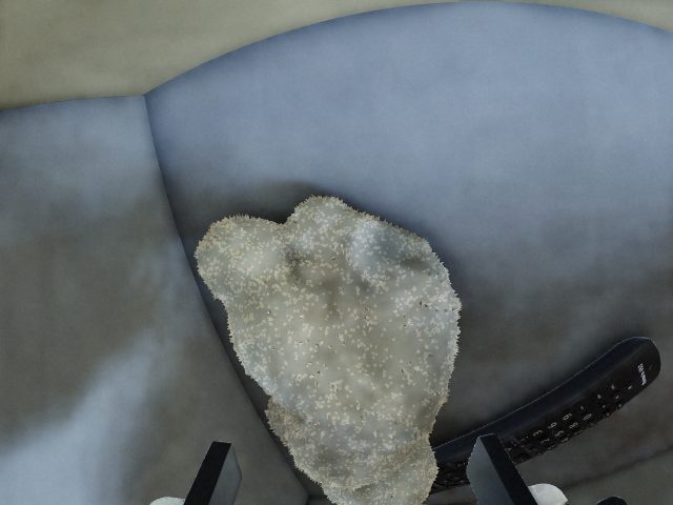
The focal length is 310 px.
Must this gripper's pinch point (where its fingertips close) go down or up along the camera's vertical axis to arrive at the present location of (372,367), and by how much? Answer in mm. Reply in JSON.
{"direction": "up", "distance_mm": 34}

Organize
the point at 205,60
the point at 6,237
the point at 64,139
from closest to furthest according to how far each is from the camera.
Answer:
the point at 6,237
the point at 64,139
the point at 205,60

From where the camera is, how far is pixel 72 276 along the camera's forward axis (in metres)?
0.092

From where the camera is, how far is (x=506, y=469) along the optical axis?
6.7cm

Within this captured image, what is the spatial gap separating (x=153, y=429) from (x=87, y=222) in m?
0.106

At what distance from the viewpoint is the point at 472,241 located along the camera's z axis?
0.415 feet

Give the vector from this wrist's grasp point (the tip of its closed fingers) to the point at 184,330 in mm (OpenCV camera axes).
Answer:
(-94, -26, 55)

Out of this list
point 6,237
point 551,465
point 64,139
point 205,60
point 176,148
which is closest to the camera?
point 6,237

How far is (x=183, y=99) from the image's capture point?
5.00 inches

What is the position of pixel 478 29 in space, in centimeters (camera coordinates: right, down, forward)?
(5.7, -8.9, 9.0)

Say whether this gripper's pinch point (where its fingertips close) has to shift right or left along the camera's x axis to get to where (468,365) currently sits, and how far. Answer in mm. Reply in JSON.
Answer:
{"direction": "right", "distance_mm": 68}

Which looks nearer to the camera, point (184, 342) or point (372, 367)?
point (372, 367)

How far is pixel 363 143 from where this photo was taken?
0.395 ft

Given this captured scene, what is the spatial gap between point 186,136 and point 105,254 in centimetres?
7.0

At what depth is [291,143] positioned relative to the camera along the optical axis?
12.6cm

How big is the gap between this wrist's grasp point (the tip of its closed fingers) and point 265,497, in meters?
0.183

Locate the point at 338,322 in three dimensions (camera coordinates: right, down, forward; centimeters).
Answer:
(0.1, 2.3, 9.9)

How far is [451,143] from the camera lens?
11.2cm

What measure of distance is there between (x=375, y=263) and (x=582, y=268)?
10.9 cm

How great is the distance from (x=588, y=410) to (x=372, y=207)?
178mm

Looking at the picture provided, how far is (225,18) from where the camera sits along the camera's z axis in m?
0.078

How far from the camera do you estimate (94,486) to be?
2.91 inches

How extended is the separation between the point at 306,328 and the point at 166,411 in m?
0.106

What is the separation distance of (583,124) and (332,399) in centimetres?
15.0

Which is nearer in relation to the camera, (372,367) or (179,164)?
(372,367)

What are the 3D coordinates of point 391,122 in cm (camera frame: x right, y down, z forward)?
(2.2, -5.2, 11.4)
